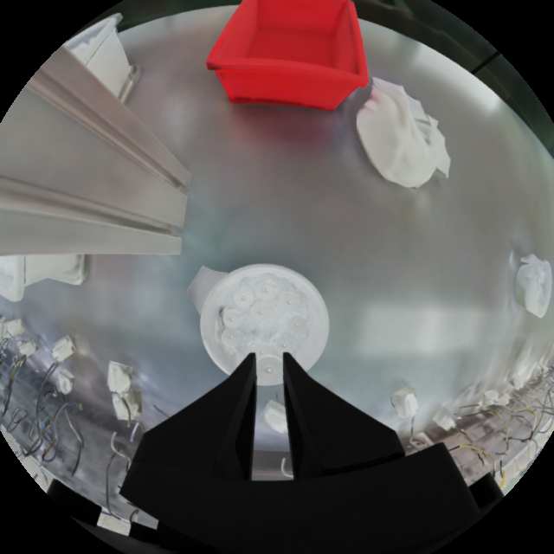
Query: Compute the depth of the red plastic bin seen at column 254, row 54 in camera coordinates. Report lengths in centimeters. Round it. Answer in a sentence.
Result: The red plastic bin seen at column 254, row 54 appears at a camera distance of 17 cm.
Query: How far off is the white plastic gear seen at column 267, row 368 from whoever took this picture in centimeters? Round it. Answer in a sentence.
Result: The estimated depth of the white plastic gear seen at column 267, row 368 from the camera is 11 cm.
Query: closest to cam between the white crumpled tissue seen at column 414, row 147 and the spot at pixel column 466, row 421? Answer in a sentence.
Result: Of the spot at pixel column 466, row 421 and the white crumpled tissue seen at column 414, row 147, the one nearer the lens is the white crumpled tissue seen at column 414, row 147.
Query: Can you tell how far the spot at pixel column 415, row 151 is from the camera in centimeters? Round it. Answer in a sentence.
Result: Along the camera's viewing axis, the spot at pixel column 415, row 151 is 14 cm out.
